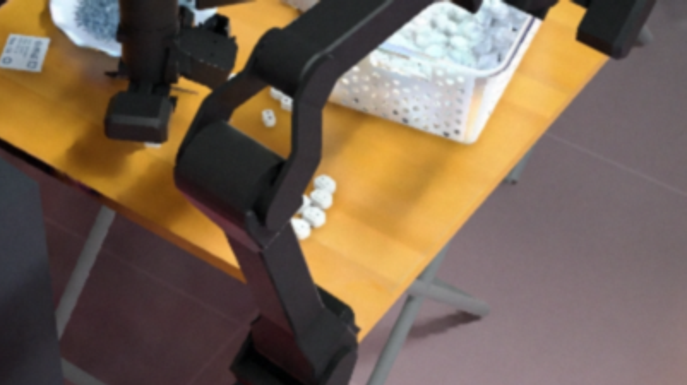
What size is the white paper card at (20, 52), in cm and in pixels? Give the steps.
Physical span ≈ 4.7 cm
Opposite edges: (3, 50), (44, 55)
Apparent span = sqrt((44 - 3)^2 + (55 - 50)^2) = 41 px
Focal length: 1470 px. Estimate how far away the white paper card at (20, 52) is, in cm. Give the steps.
Distance = focal length * physical span / apparent span = 1470 * 4.7 / 41 = 168.5 cm
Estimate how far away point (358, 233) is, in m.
1.454
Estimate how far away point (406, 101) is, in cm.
154.8
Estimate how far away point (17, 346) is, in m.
1.623
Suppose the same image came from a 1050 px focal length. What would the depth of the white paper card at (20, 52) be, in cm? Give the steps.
Distance = focal length * physical span / apparent span = 1050 * 4.7 / 41 = 120.4 cm
